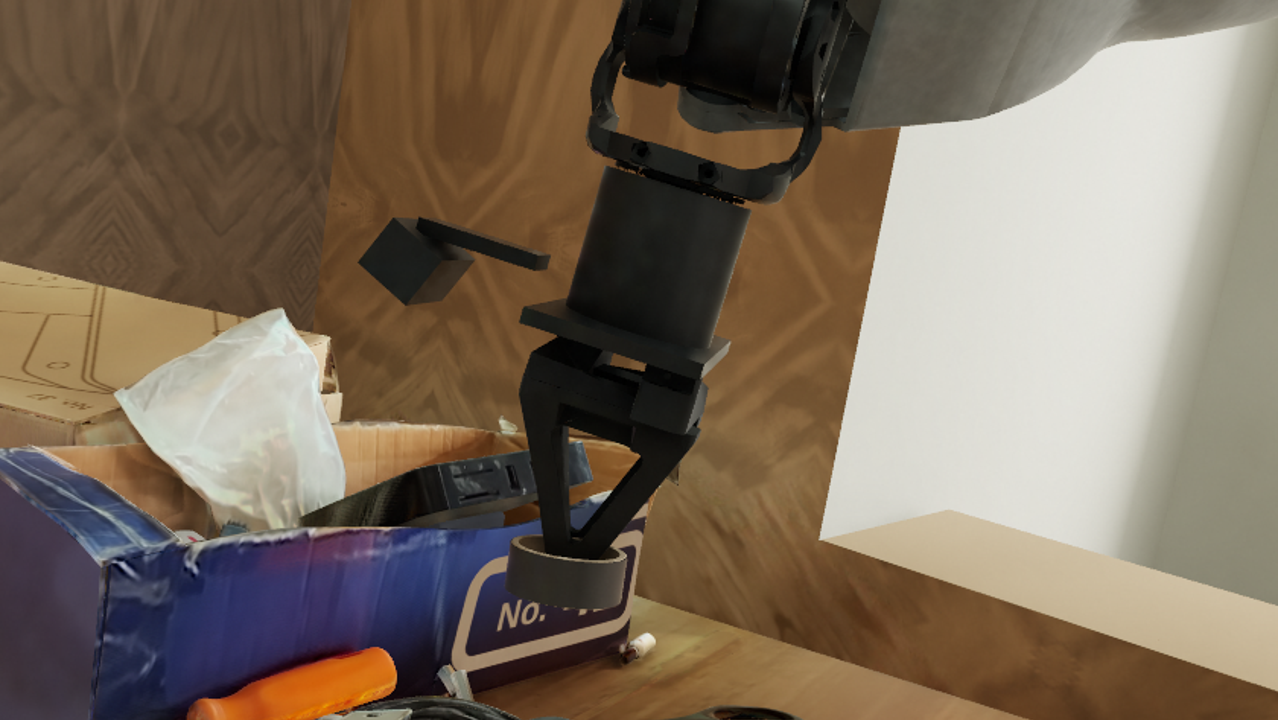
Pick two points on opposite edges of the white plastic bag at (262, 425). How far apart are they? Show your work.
Real size ≈ 8.5 cm
Opposite edges: (178, 475), (320, 392)
Size in the image = sqrt((320 - 178)^2 + (475 - 392)^2) = 164 px
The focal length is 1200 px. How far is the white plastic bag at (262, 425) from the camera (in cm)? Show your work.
Depth = focal length * real size / size in the image = 1200 * 8.5 / 164 = 62.2 cm
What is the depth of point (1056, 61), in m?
0.475
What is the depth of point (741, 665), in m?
0.749
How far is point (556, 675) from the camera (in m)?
0.684
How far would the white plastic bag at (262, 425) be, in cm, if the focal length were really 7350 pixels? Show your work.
Depth = focal length * real size / size in the image = 7350 * 8.5 / 164 = 380.9 cm
